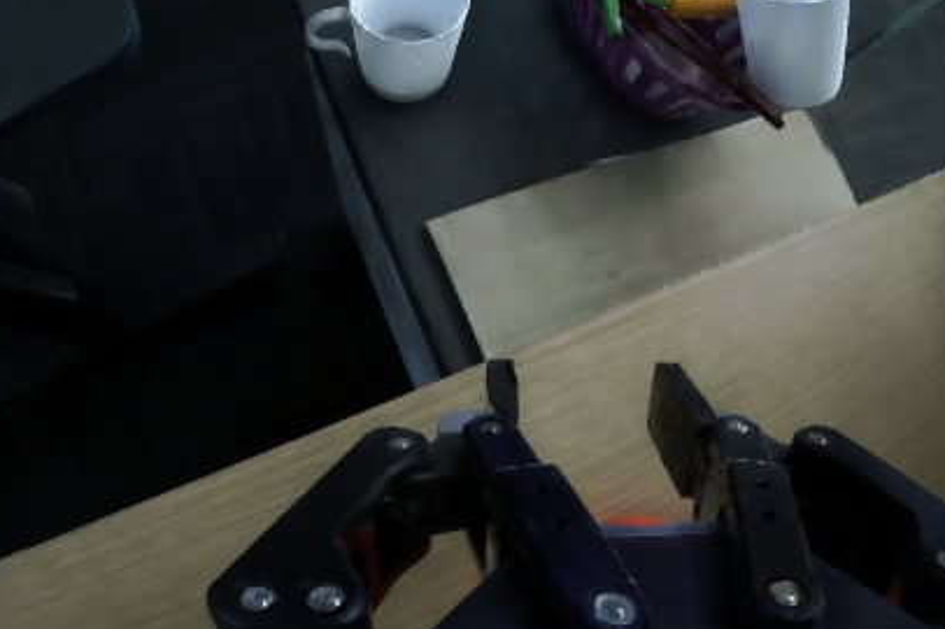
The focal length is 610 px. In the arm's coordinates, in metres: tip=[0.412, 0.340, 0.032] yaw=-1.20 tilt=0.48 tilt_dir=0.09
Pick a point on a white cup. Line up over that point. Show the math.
White cup: at (794, 5)
Going straight down, the gripper lands at: (537, 392)
Error right in the picture: about 0.151 m
Error up in the picture: about 0.209 m
Picture right, in the arm's axes = (cos(yaw), sin(yaw)) = (cos(-1.20), sin(-1.20)) = (0.362, -0.932)
Picture up, in the arm's axes = (-sin(yaw), cos(yaw)) = (0.932, 0.362)
Move = error right * picture right + error up * picture up = 0.151 * (0.362, -0.932) + 0.209 * (0.932, 0.362) = (0.249, -0.065) m
New position = tip + move = (0.412, 0.340) + (0.249, -0.065) = (0.661, 0.275) m
Distance to move = sqrt(0.249^2 + (-0.065)^2) = 0.257 m
Lined up to begin with (within 0.02 m)? 0.257 >= 0.02, so no
